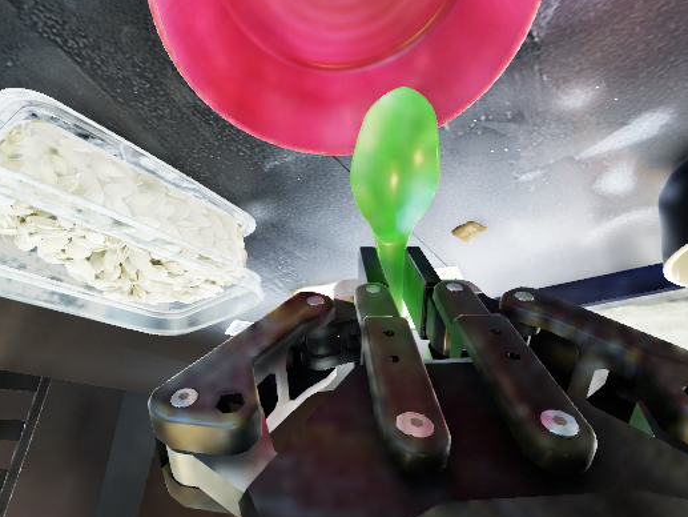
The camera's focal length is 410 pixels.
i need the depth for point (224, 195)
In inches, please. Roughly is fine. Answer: Estimated at 11in.
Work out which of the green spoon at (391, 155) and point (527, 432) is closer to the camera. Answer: Closer: point (527, 432)
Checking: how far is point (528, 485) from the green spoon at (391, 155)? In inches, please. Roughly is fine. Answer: I get 5in.
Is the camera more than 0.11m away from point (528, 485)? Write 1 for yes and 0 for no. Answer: 0
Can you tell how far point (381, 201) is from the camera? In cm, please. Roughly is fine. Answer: About 16cm.
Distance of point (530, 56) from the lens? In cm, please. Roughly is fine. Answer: Looks like 19cm.
